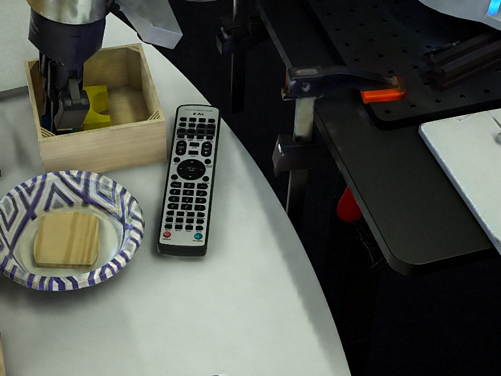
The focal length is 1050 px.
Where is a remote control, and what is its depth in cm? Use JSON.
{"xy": [201, 160], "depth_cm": 110.7}
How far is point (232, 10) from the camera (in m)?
2.53
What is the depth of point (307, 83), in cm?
95.2
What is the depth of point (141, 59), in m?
1.16
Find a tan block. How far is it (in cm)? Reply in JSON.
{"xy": [61, 232], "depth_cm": 105.1}
